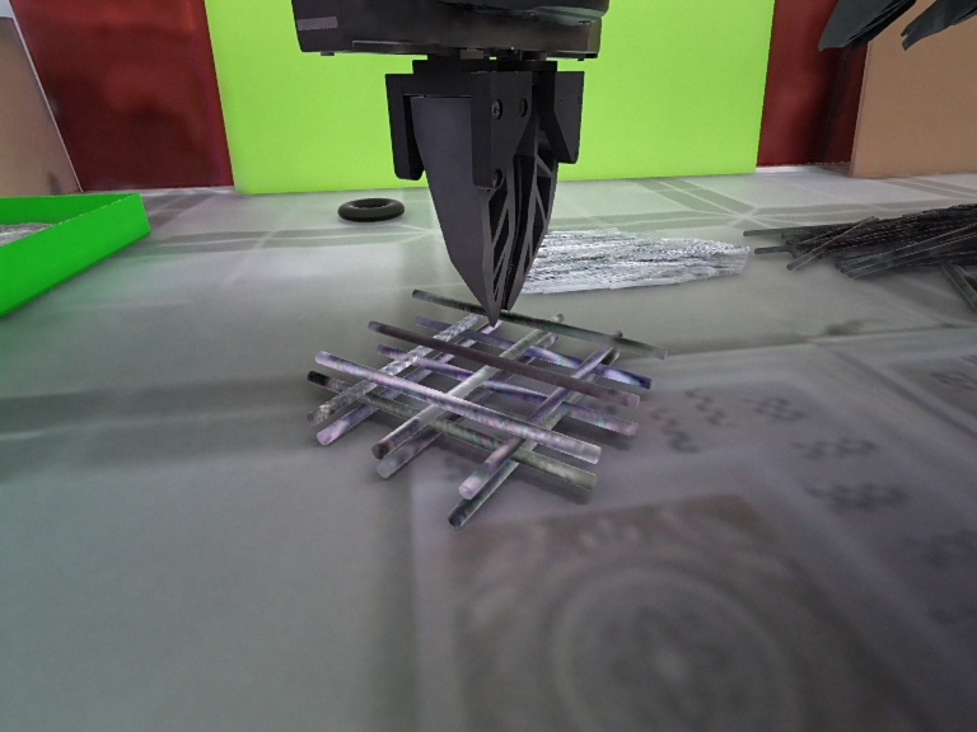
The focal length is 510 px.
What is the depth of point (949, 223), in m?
0.338
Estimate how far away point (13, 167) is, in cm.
49.9
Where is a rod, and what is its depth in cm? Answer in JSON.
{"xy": [658, 352], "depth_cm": 18.4}
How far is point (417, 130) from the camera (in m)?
0.166
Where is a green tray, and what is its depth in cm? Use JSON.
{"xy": [75, 229], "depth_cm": 33.2}
